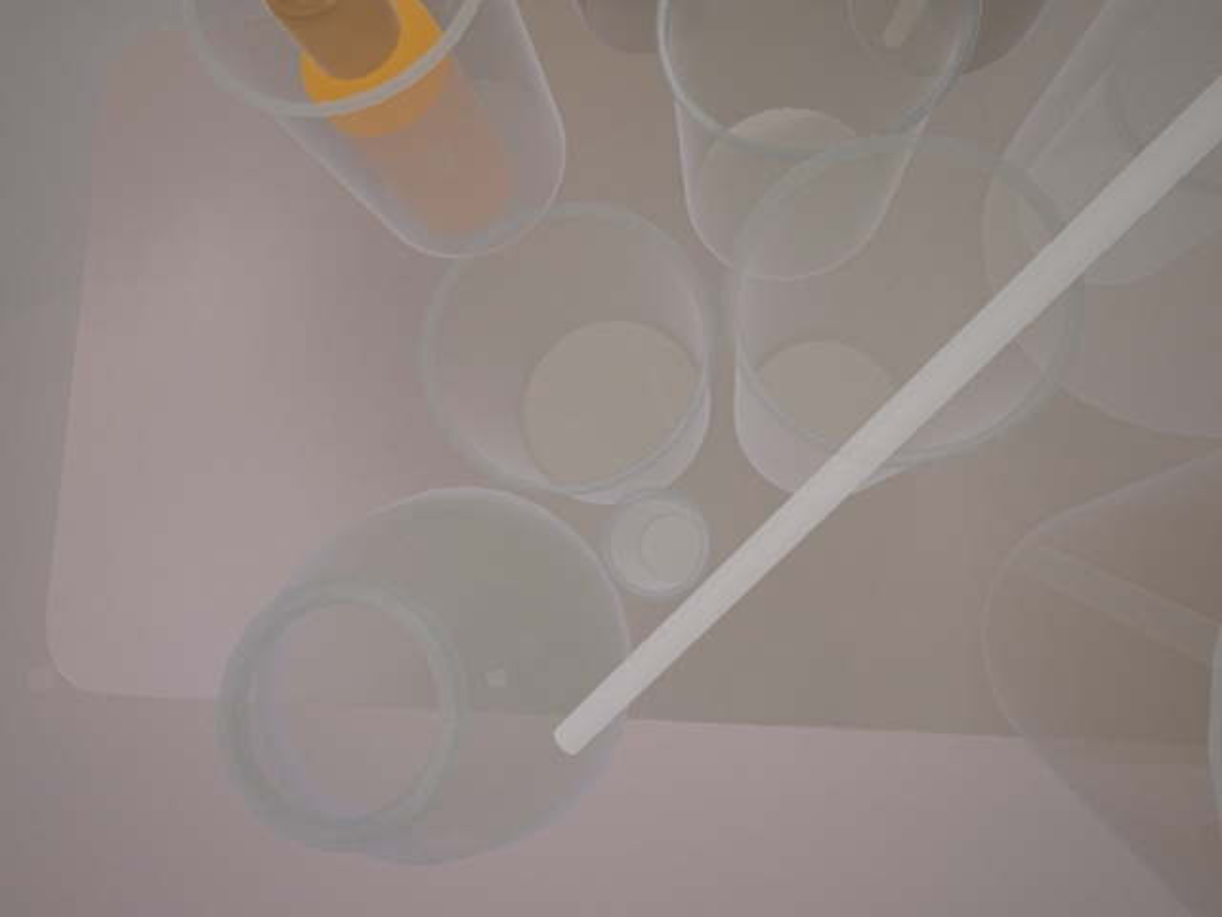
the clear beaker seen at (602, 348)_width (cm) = 5.0
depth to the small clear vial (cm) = 16.4
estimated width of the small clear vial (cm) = 2.0
